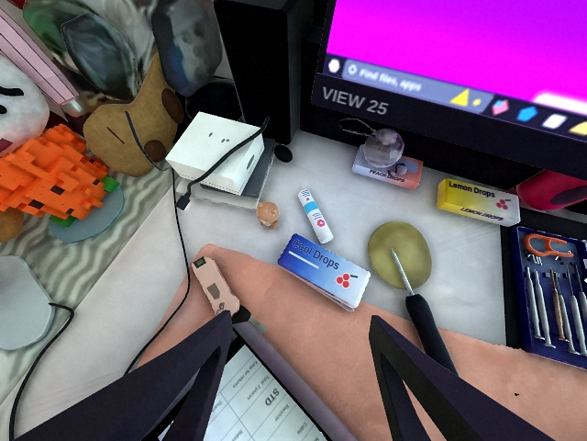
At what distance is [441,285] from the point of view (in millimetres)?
236

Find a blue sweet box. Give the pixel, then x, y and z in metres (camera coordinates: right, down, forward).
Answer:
(302, 252), at (0.009, 0.032, 0.218)

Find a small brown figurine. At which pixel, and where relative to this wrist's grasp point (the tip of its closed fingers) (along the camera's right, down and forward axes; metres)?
(265, 216), offset (-0.033, -0.054, 0.128)

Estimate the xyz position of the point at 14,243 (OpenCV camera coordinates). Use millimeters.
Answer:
(-342, 28, 262)

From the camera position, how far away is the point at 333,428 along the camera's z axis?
15.3 centimetres

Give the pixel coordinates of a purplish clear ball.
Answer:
(393,144)

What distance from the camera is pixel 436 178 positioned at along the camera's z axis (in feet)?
0.950

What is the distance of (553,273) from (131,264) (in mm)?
475

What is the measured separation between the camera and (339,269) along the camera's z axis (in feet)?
0.690

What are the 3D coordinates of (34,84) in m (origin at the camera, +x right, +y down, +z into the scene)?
(-0.259, -0.135, 0.213)

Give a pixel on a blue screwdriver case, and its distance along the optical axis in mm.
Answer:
(516, 243), 244 mm

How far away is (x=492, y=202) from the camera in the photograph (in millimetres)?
252

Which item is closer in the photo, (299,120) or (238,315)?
(238,315)

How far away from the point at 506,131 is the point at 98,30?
0.394 m

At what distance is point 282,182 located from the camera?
11.43 inches

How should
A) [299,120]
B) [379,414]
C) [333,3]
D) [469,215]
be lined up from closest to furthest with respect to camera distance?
[333,3], [379,414], [469,215], [299,120]

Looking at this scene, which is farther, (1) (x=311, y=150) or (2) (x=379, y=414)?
(1) (x=311, y=150)

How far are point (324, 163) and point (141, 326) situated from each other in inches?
11.35

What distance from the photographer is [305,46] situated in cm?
21.8

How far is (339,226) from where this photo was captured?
10.41 inches

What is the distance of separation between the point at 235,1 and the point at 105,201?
27.1 centimetres
